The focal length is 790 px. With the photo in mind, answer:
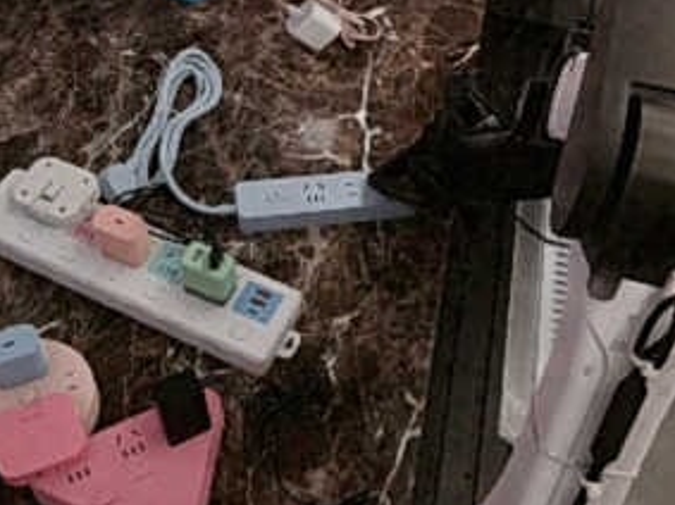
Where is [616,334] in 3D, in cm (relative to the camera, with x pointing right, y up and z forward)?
(11.5, -3.4, 33.3)

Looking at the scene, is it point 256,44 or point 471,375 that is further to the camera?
point 256,44

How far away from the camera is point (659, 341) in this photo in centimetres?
32.6

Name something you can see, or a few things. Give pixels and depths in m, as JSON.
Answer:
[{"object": "pink triangular socket", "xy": [120, 494], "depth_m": 0.551}, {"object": "white plug", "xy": [316, 27], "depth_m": 0.870}, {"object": "orange pink plug", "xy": [113, 237], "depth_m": 0.644}, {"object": "white long power strip", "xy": [225, 334], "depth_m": 0.646}]

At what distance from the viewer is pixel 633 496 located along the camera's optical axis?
2.061 feet

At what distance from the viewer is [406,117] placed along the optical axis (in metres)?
0.856

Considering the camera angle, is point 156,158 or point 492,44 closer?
point 156,158

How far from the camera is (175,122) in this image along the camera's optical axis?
2.597 ft

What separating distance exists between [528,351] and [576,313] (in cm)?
36.7

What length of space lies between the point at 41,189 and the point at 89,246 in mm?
69

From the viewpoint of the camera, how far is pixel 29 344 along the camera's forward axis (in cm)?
57.9

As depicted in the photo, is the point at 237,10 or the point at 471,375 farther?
the point at 237,10

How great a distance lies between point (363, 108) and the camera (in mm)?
859

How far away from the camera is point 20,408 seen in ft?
1.945

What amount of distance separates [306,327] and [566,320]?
1.174ft

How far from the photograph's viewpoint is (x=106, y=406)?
2.072ft

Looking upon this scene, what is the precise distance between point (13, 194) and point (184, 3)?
0.361 m

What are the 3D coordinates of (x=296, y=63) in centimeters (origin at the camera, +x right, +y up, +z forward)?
(-4.6, 21.1, 89.1)
